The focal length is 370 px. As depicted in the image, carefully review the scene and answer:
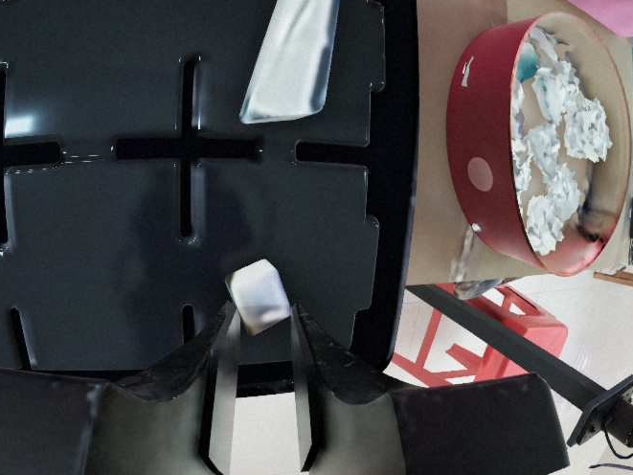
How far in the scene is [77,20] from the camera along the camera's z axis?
10.6 cm

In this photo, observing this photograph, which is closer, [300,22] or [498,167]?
[300,22]

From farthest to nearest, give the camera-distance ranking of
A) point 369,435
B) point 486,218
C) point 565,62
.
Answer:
point 565,62
point 486,218
point 369,435

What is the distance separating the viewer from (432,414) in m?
0.031

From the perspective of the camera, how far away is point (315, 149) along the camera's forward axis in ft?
0.517

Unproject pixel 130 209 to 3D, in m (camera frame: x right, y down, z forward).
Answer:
(-0.072, -0.012, 0.130)

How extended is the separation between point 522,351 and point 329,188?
693 mm

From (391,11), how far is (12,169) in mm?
185

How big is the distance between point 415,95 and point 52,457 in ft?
0.617

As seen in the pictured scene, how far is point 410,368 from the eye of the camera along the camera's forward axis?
1165 millimetres

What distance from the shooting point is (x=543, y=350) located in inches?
24.92

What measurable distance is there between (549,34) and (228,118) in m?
0.426

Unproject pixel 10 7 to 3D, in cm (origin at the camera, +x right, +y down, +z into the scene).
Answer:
(-11.9, -9.8, 9.2)

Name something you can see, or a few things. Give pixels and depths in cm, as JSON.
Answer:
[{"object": "white tapered block", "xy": [297, 30], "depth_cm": 11.7}, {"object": "small white block", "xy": [258, 293], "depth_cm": 13.5}, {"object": "black plastic tray", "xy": [58, 49], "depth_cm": 10.6}]

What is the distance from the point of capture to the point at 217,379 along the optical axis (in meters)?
0.084

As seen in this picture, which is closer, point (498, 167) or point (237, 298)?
point (237, 298)

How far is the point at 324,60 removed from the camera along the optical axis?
0.124 metres

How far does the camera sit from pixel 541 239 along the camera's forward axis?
1.300 feet
